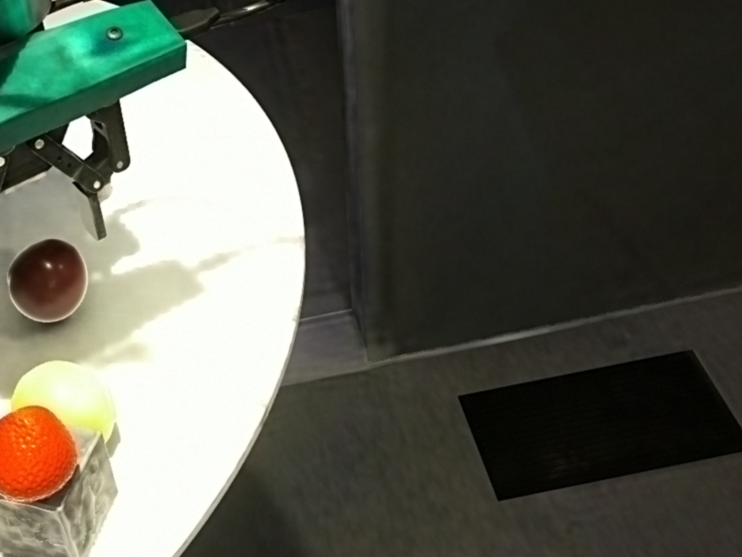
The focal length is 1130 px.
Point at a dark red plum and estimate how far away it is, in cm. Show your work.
Pixel: (41, 274)
Edges: (40, 241), (55, 321)
Size in pixels = √((55 - 40)² + (321 - 241)²) = 81 px
True size ≈ 5.2 cm
Distance = focal length · true size / size in pixels = 1130 · 5.2 / 81 = 72.5 cm
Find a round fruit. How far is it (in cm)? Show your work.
Pixel: (35, 444)
Edges: (2, 417), (51, 493)
Size in pixels = √((51 - 2)² + (493 - 417)²) = 90 px
True size ≈ 4.4 cm
Distance = focal length · true size / size in pixels = 1130 · 4.4 / 90 = 55.2 cm
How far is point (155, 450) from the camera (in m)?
0.649
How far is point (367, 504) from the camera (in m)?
1.892
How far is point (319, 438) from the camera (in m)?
2.008
